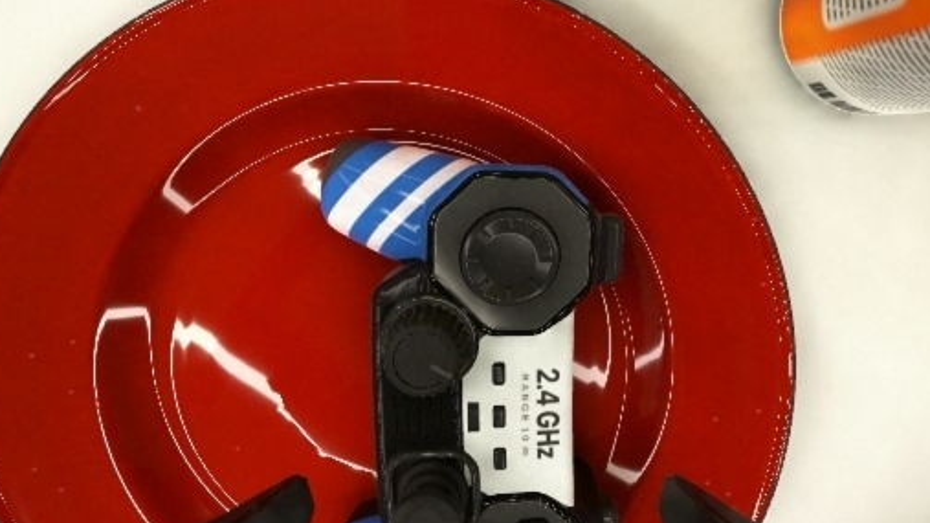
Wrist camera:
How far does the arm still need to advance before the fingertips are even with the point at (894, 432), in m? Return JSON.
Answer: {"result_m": 0.057}
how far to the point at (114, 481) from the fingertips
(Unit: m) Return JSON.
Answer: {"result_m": 0.147}
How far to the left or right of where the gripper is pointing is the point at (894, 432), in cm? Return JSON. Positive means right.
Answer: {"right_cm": 14.6}
